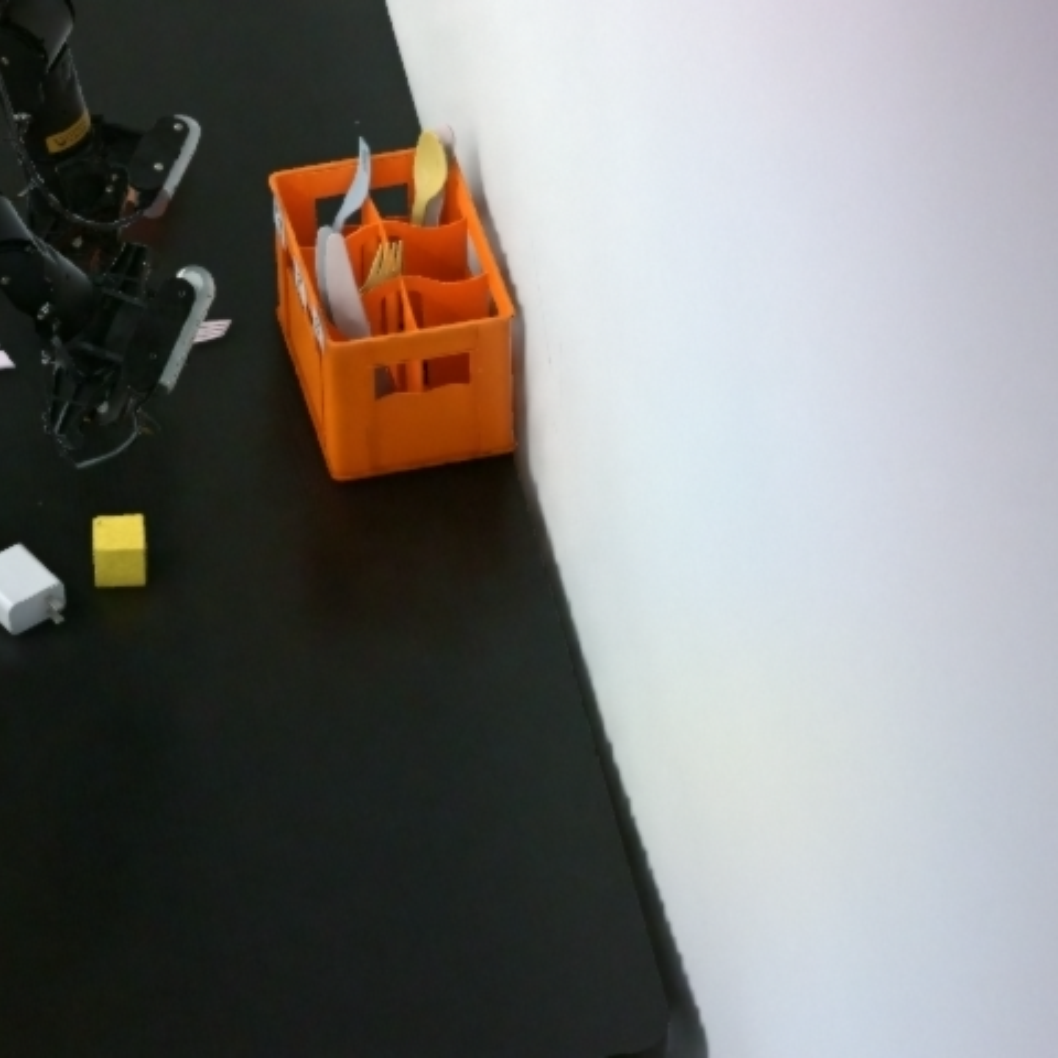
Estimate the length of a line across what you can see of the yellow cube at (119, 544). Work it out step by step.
Actual span ≈ 4.8 cm
Edges: (118, 515), (122, 586)
Span in the image = √((122 − 118)² + (586 − 515)²) = 71 px
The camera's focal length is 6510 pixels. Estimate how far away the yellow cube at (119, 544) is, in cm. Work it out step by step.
Distance = focal length × actual span / span in the image = 6510 × 4.8 / 71 = 440.1 cm
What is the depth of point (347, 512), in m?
4.519
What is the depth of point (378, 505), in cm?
452.3
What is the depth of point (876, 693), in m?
3.477
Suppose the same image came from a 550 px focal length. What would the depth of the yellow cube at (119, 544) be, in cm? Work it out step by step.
Distance = focal length × actual span / span in the image = 550 × 4.8 / 71 = 37.2 cm
